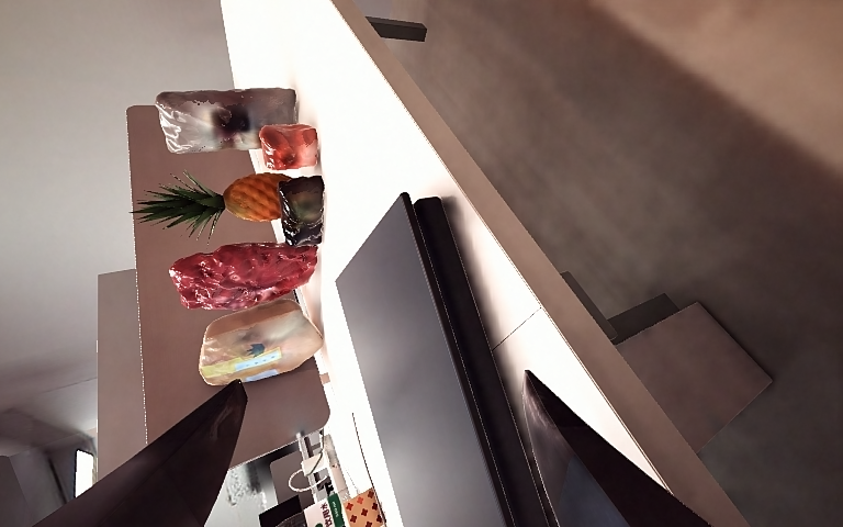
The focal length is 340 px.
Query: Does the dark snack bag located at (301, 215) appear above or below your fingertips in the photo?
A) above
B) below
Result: A) above
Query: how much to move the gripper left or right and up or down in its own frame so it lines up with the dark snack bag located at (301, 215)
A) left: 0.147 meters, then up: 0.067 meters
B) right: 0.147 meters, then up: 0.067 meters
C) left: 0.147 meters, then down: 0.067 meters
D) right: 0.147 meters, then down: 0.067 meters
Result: C) left: 0.147 meters, then down: 0.067 meters
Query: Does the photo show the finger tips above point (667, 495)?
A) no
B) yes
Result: B) yes
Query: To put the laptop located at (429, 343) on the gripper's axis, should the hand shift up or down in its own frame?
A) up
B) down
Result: B) down
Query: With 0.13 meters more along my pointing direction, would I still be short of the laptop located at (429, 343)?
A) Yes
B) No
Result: B) No
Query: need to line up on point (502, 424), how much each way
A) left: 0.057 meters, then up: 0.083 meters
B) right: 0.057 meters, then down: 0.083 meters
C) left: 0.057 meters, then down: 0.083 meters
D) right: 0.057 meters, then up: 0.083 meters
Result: B) right: 0.057 meters, then down: 0.083 meters
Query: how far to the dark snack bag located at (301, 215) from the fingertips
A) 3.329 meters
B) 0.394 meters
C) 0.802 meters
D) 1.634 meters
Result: B) 0.394 meters
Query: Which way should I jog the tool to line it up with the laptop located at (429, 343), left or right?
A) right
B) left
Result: A) right
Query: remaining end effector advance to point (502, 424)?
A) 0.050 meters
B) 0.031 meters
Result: A) 0.050 meters
